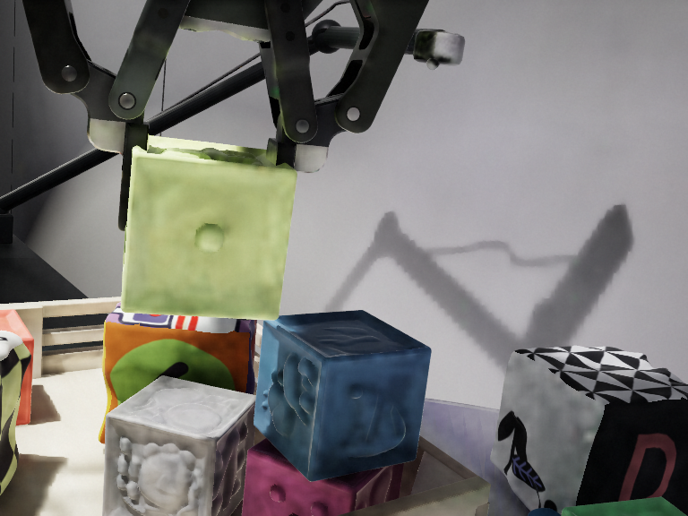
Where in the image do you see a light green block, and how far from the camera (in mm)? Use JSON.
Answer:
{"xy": [223, 250], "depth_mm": 245}

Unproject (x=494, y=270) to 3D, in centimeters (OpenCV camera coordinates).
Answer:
(22.1, 1.9, 105.9)

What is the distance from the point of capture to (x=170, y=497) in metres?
0.326

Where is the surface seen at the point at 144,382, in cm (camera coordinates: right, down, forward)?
(-10.6, 6.6, 38.5)

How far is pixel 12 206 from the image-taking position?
1.087 m

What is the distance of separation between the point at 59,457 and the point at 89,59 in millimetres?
233

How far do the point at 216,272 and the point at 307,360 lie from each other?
0.214 ft

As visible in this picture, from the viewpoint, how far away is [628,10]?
878 mm

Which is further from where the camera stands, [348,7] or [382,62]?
[348,7]

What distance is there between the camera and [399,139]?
1208mm

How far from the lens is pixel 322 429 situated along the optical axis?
288mm

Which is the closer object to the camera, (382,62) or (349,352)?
(382,62)

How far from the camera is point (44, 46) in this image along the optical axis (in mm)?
225

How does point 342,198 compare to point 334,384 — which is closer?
point 334,384

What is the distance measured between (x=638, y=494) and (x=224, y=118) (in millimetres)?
1439

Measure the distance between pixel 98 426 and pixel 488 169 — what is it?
762 millimetres

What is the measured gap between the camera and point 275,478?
1.021 feet

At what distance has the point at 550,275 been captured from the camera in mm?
983

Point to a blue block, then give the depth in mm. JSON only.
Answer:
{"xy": [339, 390], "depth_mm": 289}
